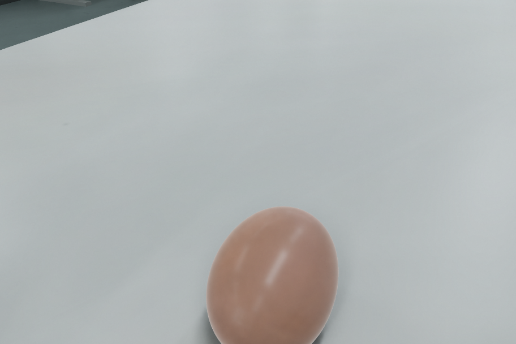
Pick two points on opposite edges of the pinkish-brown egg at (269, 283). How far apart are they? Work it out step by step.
Actual size ≈ 4.2 cm
Endpoints: (211, 264), (333, 305)
Size in the image = sqrt((333 - 211)^2 + (305 - 264)^2) = 129 px
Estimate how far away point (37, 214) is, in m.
0.223
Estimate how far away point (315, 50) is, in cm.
41.8
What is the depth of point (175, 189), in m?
0.237
